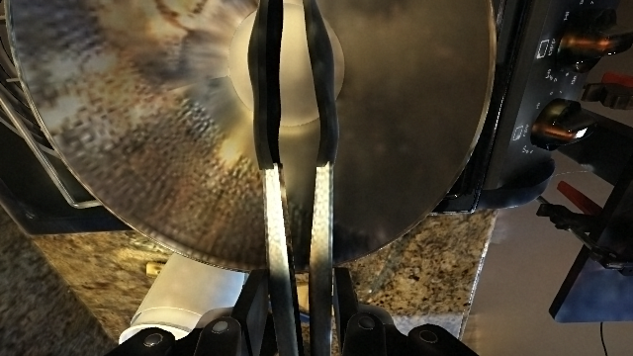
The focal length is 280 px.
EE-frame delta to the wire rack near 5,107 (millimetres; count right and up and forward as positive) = (-254, 93, 119)
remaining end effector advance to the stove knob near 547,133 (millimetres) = 147
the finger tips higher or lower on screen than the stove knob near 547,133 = lower
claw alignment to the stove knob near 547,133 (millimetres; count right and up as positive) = (227, 71)
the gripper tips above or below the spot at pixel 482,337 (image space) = above
